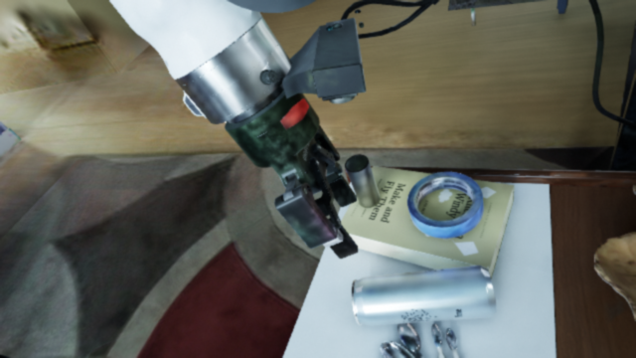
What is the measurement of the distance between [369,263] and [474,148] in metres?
0.809

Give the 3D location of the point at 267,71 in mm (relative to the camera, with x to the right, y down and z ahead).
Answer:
(-38, -81, 294)

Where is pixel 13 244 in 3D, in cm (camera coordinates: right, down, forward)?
(-123.8, 26.5, 159.7)

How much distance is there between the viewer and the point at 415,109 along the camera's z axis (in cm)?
143.7

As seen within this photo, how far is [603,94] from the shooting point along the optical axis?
47.35 inches

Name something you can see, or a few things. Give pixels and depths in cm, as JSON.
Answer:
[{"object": "blue tape roll", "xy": [462, 226], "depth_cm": 48.1}, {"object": "cylinder", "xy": [372, 194], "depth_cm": 55.6}, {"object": "silver can", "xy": [441, 295], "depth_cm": 42.7}, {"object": "long black cable", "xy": [594, 95], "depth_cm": 59.0}]

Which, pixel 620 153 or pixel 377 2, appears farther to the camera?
pixel 620 153

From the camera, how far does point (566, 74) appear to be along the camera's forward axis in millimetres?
1321

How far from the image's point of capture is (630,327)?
398 millimetres

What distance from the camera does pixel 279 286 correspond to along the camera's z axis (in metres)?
1.055

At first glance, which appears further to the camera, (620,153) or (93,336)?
(93,336)

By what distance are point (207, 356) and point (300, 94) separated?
33.81 inches

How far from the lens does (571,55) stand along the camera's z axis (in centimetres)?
138.2

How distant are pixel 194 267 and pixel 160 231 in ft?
0.839

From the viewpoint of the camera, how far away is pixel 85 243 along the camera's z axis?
1.453 metres

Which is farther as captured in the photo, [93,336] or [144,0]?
[93,336]

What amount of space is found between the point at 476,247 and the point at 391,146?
88.4 centimetres

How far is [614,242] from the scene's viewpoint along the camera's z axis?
0.414 metres
